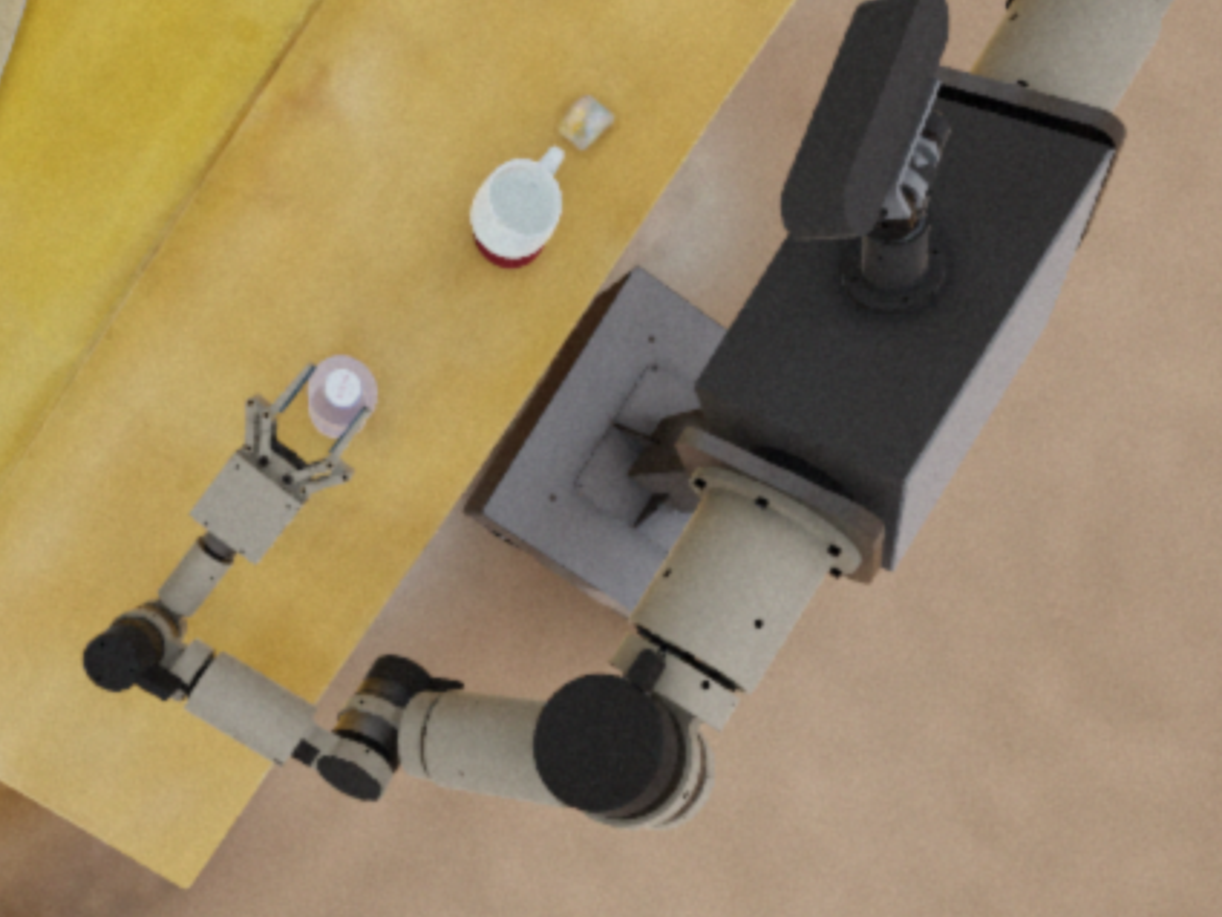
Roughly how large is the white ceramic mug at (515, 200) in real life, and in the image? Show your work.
True span: about 10.0 cm
Edges: (474, 199), (561, 203)
Span in pixels = sqrt((561 - 474)^2 + (203 - 199)^2) = 87 px
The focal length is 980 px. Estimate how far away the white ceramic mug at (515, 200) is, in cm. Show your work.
Depth = focal length * true span / span in pixels = 980 * 10.0 / 87 = 112.6 cm
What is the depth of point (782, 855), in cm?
210.5
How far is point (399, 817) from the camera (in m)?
1.969
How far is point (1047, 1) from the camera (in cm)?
79.8
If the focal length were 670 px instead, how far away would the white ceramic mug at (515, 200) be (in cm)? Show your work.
Depth = focal length * true span / span in pixels = 670 * 10.0 / 87 = 77.0 cm
